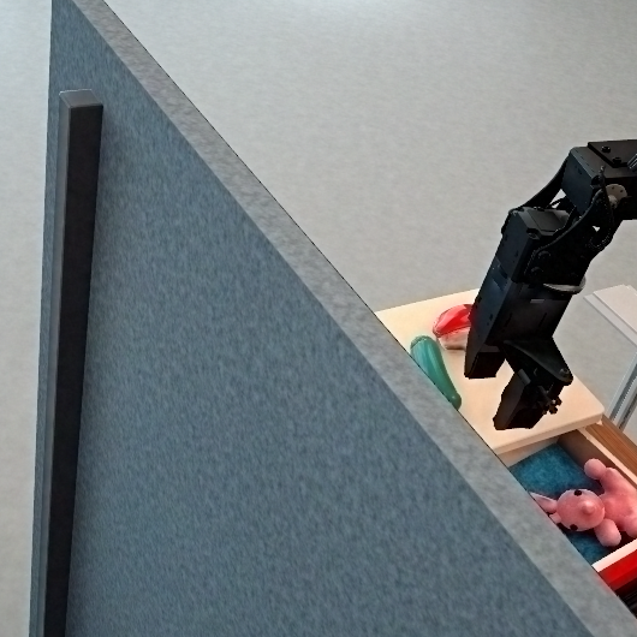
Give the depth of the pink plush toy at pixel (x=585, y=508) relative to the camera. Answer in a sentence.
Measured from the camera, the pink plush toy at pixel (x=585, y=508) is 0.691 metres away.
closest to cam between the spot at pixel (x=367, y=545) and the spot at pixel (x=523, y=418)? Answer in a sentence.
Of the spot at pixel (x=367, y=545) and the spot at pixel (x=523, y=418), nearest the camera position is the spot at pixel (x=367, y=545).
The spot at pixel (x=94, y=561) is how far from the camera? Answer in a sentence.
Relative to the camera, the spot at pixel (x=94, y=561) sits at a depth of 0.854 metres.
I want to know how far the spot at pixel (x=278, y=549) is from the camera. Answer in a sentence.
The spot at pixel (x=278, y=549) has a depth from the camera of 0.545 metres.
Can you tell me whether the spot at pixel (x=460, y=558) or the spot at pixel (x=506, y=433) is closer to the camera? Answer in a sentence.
Comparing how far the spot at pixel (x=460, y=558) and the spot at pixel (x=506, y=433) are from the camera, the nearer is the spot at pixel (x=460, y=558).
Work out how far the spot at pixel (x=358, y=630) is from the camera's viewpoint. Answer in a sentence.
The distance between the lens and the spot at pixel (x=358, y=630) is 0.487 metres.
